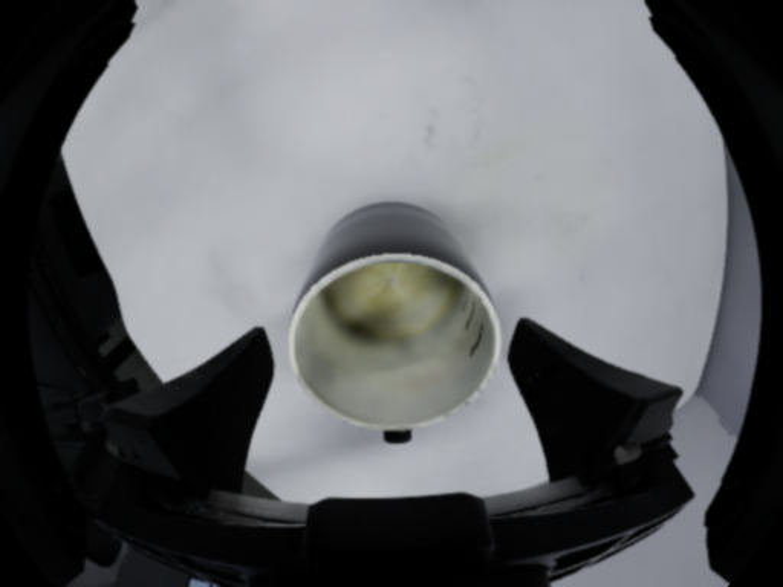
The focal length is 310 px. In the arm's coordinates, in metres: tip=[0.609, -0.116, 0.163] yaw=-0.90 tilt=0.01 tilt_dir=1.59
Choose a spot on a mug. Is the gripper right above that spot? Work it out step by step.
Mug: at (376, 314)
Where the gripper would land: (387, 277)
Offset right in the picture ≈ -0.007 m
Offset up in the picture ≈ -0.025 m
Picture right, in the arm's axes = (cos(yaw), sin(yaw)) = (cos(-0.90), sin(-0.90)) = (0.622, -0.783)
Picture up, in the arm's axes = (-sin(yaw), cos(yaw)) = (0.783, 0.622)
Move = offset right · picture right + offset up · picture up = -0.007 · (0.622, -0.783) + (-0.025) · (0.783, 0.622) = (-0.024, -0.010) m
Goal = tip + move = (0.609, -0.116) + (-0.024, -0.010) = (0.585, -0.126) m
Length of the move = √((-0.024)² + (-0.010)²) = 0.026 m
Lined up (within 0.02 m)? 0.026 ≥ 0.02, so no
